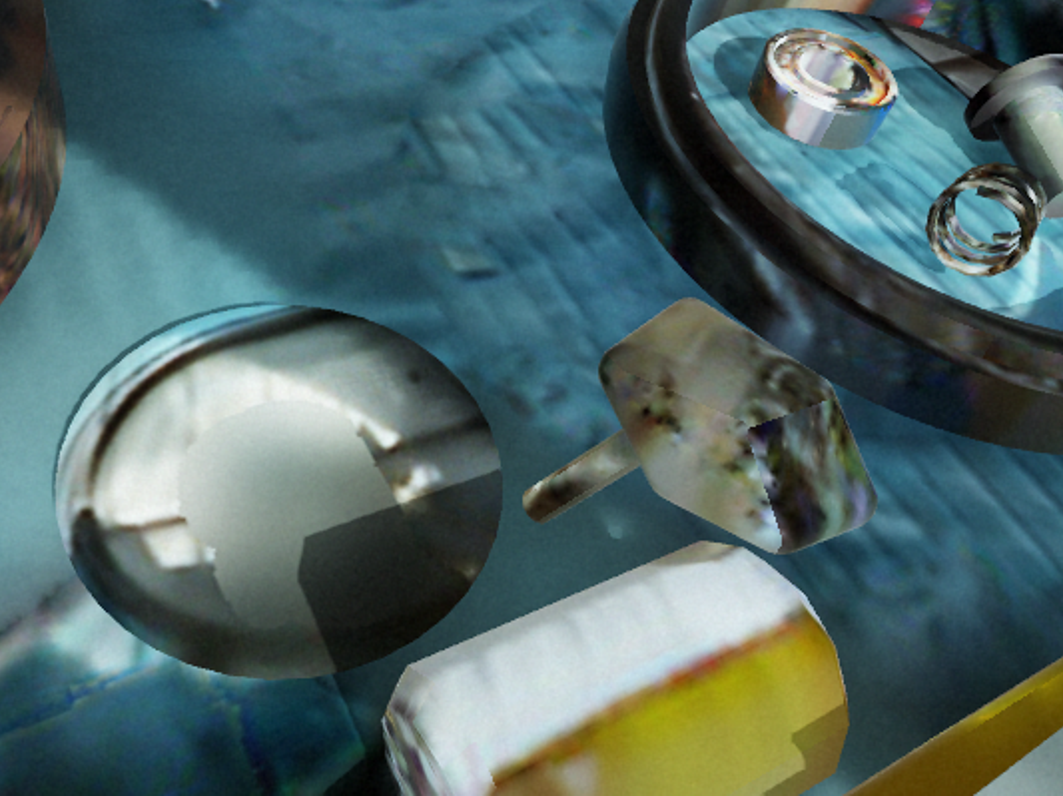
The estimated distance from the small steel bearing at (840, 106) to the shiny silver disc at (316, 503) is 16 cm.
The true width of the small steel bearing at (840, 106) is 3 cm.
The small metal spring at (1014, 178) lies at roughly 20 cm from the camera.
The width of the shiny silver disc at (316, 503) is 7 cm.
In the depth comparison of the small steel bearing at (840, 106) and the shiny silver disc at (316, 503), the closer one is the shiny silver disc.
